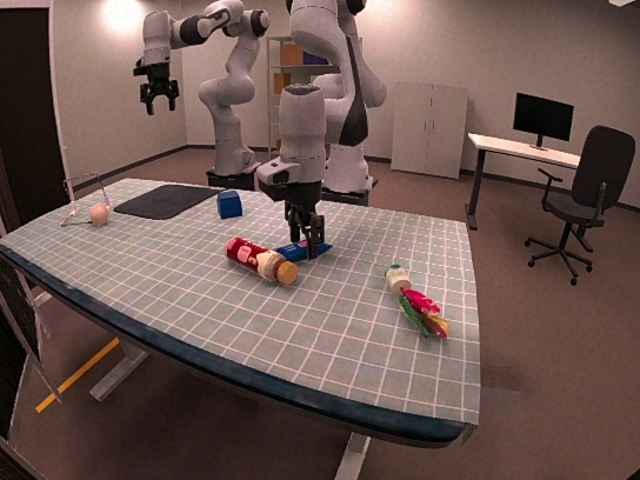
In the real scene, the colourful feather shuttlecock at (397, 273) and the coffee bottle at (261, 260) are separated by 25.3 centimetres, point to point.
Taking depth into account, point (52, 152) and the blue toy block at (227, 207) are 120.4 centimetres apart.
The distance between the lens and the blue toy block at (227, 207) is 88.1 centimetres.
